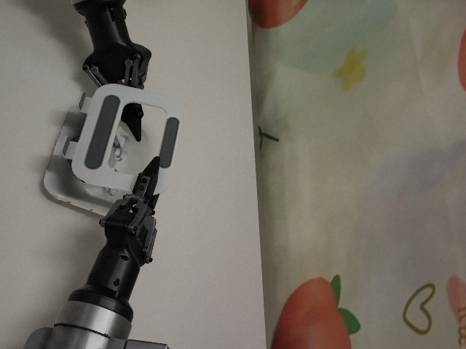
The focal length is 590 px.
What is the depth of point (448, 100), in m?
0.76
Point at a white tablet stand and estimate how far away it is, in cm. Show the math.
Position in the image: (87, 137)
Opposite edges: (95, 212), (139, 88)
Size in pixels = sqrt((139 - 95)^2 + (212 - 88)^2) = 132 px
Physical size ≈ 16.8 cm
Distance from the camera = focal length * physical size / size in pixels = 590 * 16.8 / 132 = 75.1 cm
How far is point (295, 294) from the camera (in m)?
0.90
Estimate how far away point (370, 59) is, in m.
0.88
